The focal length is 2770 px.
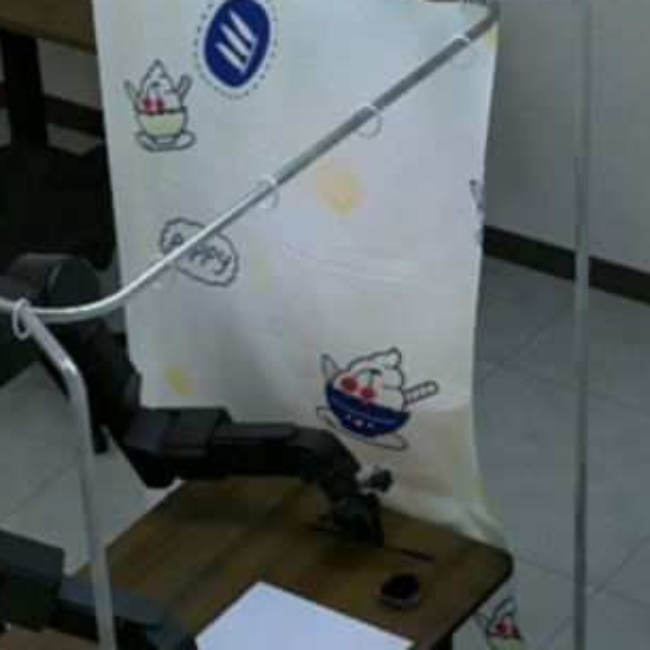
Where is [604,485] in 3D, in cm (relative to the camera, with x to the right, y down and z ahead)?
(59.3, 34.0, 586.5)

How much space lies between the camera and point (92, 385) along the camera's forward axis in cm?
443.0

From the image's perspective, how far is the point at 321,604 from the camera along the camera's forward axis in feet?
14.348

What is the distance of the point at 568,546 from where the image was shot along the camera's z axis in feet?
18.663

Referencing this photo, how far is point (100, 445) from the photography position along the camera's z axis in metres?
6.016

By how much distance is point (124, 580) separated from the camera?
175.15 inches

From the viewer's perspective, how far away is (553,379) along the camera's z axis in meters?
6.216

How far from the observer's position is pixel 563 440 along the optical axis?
19.720ft

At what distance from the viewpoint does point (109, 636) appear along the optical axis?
3358mm

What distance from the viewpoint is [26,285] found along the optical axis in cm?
427.2
